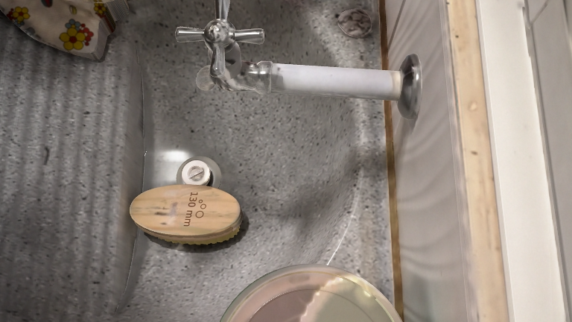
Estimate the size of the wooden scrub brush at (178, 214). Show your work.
Actual size: about 13.5 cm
Edge pixels: (130, 214), (242, 214)
Size in pixels = 242 - 130 = 112 px
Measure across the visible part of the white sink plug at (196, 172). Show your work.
Actual size: about 3.5 cm
Edge pixels: (181, 172), (209, 172)
Size in pixels = 209 - 181 = 28 px
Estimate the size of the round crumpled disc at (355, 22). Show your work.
Actual size: about 3.4 cm
Edge pixels: (344, 11), (367, 34)
Size in pixels = sqrt((367 - 344)^2 + (34 - 11)^2) = 33 px
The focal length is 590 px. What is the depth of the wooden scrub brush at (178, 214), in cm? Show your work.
Depth = focal length * actual size / size in pixels = 590 * 13.5 / 112 = 71.1 cm
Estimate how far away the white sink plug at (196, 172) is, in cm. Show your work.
Depth = focal length * actual size / size in pixels = 590 * 3.5 / 28 = 73.8 cm
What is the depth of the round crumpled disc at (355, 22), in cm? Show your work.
Depth = focal length * actual size / size in pixels = 590 * 3.4 / 33 = 60.8 cm
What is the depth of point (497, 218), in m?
0.334
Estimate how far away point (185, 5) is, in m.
0.706
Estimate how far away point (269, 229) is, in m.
0.699
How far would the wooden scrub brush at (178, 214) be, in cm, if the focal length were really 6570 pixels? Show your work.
Depth = focal length * actual size / size in pixels = 6570 * 13.5 / 112 = 791.9 cm
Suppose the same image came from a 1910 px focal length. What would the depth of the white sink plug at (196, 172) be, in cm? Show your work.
Depth = focal length * actual size / size in pixels = 1910 * 3.5 / 28 = 238.8 cm
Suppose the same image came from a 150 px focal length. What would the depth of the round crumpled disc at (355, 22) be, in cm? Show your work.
Depth = focal length * actual size / size in pixels = 150 * 3.4 / 33 = 15.5 cm
